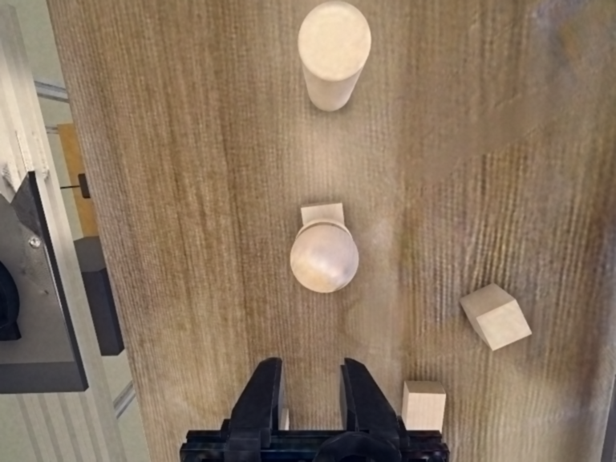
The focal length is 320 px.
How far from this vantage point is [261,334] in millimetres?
265

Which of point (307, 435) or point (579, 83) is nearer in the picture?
point (307, 435)

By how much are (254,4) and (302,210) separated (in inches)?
5.44

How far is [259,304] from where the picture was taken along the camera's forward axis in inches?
10.17

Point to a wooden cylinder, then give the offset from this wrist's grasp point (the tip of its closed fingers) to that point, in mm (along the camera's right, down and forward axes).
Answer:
(329, 69), offset (7, -144, -35)

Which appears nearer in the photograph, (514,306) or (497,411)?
(514,306)

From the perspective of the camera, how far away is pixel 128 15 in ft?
0.702

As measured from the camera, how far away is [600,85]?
0.211 metres

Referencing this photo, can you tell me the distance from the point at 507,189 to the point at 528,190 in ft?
0.050

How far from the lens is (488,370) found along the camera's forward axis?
262 millimetres

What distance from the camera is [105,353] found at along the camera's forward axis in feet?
1.852

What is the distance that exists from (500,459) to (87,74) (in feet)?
1.486

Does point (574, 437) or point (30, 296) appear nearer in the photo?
point (30, 296)

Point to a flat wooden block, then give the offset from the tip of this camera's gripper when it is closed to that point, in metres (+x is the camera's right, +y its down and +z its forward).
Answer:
(307, 216), offset (-0.002, -0.087, 0.058)

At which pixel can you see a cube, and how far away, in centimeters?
[502,313], 21.9 centimeters

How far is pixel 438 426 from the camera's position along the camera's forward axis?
0.259m

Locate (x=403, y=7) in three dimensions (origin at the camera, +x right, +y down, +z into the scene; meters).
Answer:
(0.061, -0.144, 0.206)

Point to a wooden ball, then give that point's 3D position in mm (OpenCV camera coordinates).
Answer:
(325, 254), at (10, 13, 180)

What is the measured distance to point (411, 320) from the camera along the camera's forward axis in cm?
25.5

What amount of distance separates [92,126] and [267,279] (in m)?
0.170

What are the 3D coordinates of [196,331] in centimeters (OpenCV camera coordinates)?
(-9.3, 8.4, 26.7)
